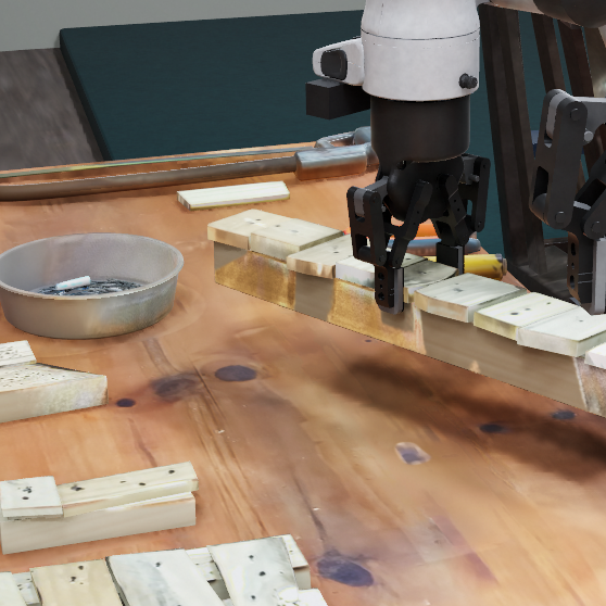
- How far off is the pale offcut at (203, 198) from whoever took this picture, in m? Round it.
= 2.1
- Please tell me the depth of the hacksaw at (314, 161) as seen from the camera. Give it in m. Round it.
= 2.2
- Estimate the camera's range to the pointed plank at (70, 387). Give it in m. Round it.
= 1.6
- Distance from camera to the point at (447, 67): does it exceed 0.89 metres? Yes or no?
= Yes.
- I need to know: is the point at (154, 240) over 4.6 metres from the camera? Yes or no?
= No.
- From the camera's viewpoint, is the point at (295, 543) closer in than the point at (95, 395)? Yes or no?
= Yes.
- Is the point at (370, 519) out past 0.7 metres from the camera? Yes or no?
= Yes.
- Check the photo: how much farther is the point at (594, 59) than the point at (49, 276), in m? Round it.
= 0.8
